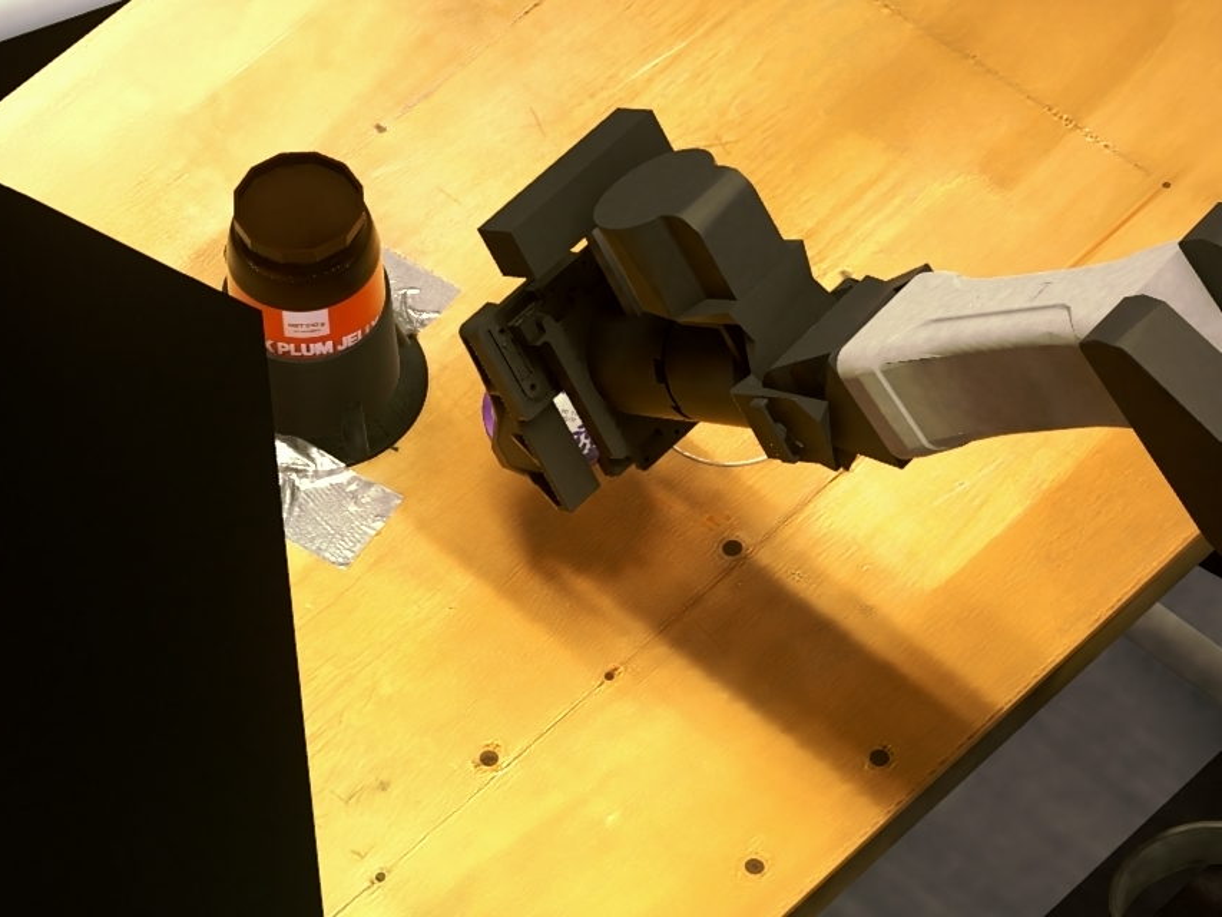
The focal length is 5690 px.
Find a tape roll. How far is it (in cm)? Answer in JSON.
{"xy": [1186, 846], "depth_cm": 251.0}
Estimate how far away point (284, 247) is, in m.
2.563
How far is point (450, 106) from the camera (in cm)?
277.5
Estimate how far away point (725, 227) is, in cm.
235.6
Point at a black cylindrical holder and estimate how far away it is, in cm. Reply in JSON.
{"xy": [340, 401], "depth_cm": 262.8}
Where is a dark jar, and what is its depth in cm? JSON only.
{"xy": [320, 221], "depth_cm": 257.2}
